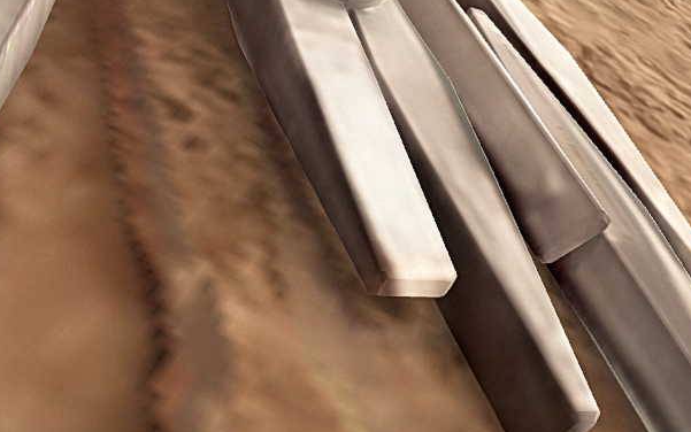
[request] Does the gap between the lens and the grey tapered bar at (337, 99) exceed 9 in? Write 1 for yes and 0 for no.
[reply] 0
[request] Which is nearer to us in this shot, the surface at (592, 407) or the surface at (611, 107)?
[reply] The surface at (592, 407).
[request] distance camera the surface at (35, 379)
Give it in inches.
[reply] 3.7 in.
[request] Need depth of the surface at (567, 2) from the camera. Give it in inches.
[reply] 12.4 in.
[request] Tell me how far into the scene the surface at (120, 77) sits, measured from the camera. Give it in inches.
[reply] 5.9 in.
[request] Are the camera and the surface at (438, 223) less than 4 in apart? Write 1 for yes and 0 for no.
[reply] 0
